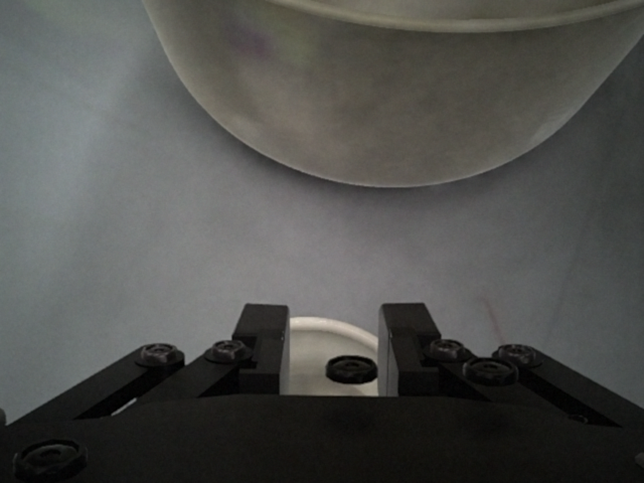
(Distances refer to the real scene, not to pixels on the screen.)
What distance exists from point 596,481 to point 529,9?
0.098m

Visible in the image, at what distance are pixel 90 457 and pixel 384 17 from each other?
3.95 inches

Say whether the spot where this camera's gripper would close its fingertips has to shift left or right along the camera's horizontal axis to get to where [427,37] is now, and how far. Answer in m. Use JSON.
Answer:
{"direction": "right", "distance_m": 0.021}

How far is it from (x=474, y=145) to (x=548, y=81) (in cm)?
3.2

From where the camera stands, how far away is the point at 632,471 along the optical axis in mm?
72

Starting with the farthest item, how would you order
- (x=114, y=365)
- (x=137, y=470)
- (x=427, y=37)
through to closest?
(x=427, y=37) → (x=114, y=365) → (x=137, y=470)

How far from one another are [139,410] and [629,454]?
0.051m

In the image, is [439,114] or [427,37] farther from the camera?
[439,114]

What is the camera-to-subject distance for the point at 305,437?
78 mm

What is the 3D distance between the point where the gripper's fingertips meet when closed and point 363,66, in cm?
7.1

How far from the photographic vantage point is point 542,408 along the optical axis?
9.3 centimetres

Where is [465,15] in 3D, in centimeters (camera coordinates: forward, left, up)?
(14.2, -2.7, 4.2)

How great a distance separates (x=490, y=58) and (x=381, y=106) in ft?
0.104

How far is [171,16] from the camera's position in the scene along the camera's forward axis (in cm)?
20.6

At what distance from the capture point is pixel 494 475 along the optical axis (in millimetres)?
71

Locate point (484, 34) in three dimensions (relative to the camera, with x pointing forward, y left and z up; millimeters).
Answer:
(165, -36, 45)

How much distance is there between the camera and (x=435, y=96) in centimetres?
19.0

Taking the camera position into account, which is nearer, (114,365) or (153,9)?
(114,365)

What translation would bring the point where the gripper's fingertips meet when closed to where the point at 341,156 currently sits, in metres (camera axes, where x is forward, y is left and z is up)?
(0.086, -0.004, 0.044)

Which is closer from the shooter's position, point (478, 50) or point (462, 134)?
point (478, 50)

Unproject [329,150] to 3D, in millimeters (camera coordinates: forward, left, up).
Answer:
(226, -2, 27)

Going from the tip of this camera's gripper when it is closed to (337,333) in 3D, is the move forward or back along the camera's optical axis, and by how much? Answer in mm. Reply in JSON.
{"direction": "forward", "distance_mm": 44}

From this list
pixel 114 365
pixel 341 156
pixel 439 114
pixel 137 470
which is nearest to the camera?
pixel 137 470

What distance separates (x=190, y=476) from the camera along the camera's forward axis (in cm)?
7.0

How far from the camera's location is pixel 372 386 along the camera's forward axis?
0.719 ft

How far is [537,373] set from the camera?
0.104 metres

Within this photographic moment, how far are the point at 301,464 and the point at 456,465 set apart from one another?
0.049 feet
